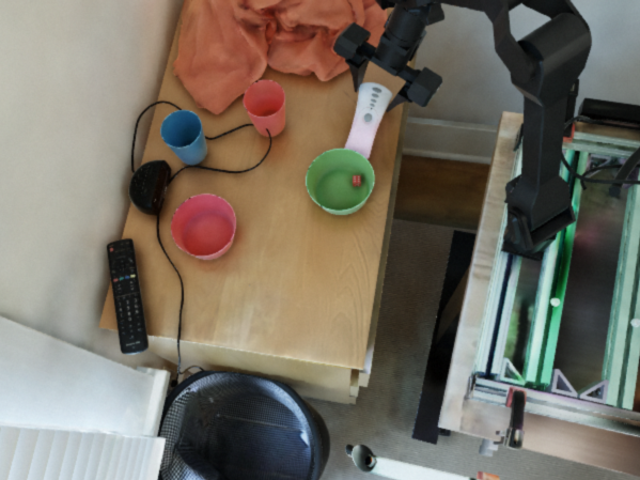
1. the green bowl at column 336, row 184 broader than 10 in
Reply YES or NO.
NO
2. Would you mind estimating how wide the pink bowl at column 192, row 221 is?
approximately 4.6 in
